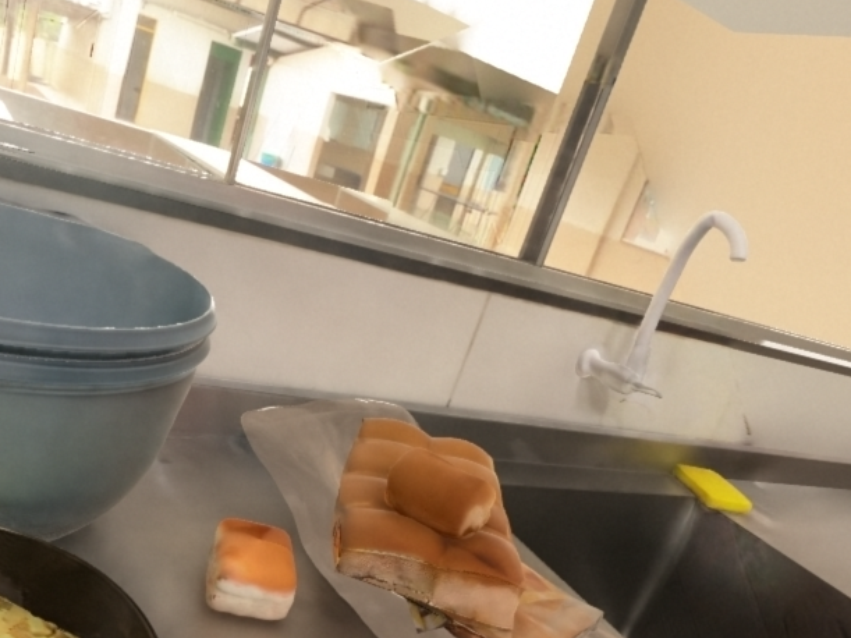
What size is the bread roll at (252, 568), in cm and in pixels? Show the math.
Physical size ~ 7.8 cm
Edge pixels: (245, 616), (260, 523)
Apparent size = sqrt((260 - 245)**2 + (616 - 523)**2) = 94 px
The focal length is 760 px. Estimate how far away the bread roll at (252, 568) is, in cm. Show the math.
Depth = focal length * physical size / apparent size = 760 * 7.8 / 94 = 63.1 cm
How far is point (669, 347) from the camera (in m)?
1.20
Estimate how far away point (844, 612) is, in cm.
104.0
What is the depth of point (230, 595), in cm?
57.5
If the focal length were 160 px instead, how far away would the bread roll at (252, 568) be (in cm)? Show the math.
Depth = focal length * physical size / apparent size = 160 * 7.8 / 94 = 13.3 cm
